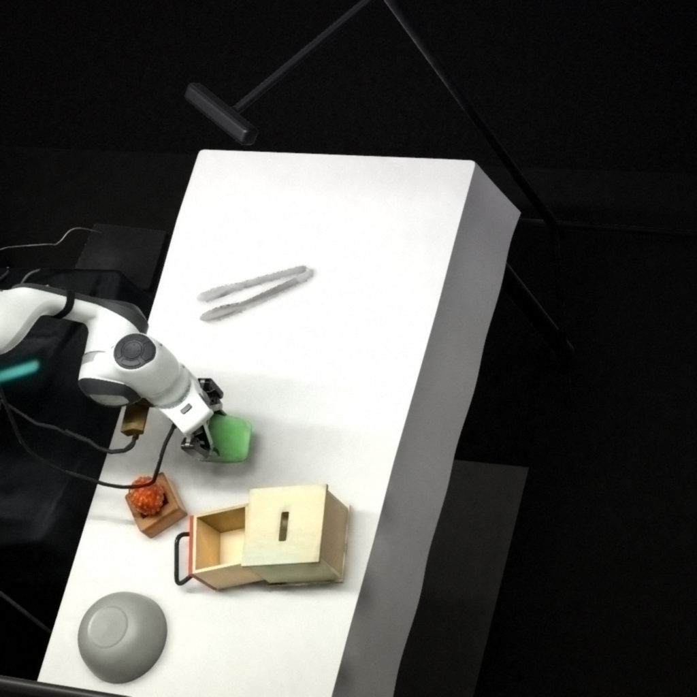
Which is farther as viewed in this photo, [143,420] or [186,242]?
[186,242]

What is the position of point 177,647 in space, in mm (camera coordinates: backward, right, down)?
(-4384, -306, 535)

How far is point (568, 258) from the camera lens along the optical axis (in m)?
5.279

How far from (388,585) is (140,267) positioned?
1.021 m

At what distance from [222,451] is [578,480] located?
0.962 meters

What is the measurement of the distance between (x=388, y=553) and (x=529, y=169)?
133.7cm

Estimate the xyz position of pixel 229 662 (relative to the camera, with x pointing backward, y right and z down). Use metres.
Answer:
(-4.328, -0.211, 0.554)

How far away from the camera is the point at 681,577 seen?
4.864m

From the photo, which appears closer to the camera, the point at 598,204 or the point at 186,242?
the point at 186,242

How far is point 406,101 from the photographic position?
18.479ft

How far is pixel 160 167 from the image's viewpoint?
19.167 ft

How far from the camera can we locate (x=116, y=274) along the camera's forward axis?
4725mm

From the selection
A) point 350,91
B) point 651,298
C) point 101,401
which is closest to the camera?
point 101,401

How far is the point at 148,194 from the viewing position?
5822mm

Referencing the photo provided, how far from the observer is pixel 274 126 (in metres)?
5.757

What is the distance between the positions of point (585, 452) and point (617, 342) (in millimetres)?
252

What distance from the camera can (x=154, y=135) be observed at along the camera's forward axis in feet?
19.341
